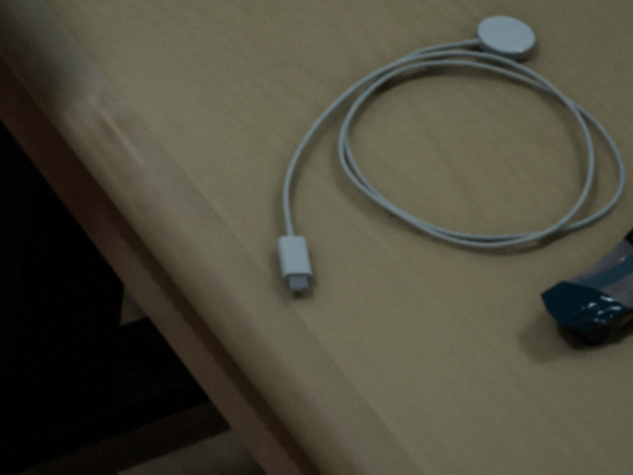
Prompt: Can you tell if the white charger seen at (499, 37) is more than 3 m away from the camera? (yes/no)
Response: No.

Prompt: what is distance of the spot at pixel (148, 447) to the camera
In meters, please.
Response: The distance from the camera to the spot at pixel (148, 447) is 2.41 m.

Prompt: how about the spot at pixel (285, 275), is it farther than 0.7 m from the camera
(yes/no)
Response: Yes.

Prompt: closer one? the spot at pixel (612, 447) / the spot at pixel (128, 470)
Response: When the spot at pixel (612, 447) and the spot at pixel (128, 470) are compared by distance to the camera, the closer is the spot at pixel (612, 447).

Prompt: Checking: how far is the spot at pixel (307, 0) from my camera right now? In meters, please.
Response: The z-distance from the camera to the spot at pixel (307, 0) is 1.57 m.

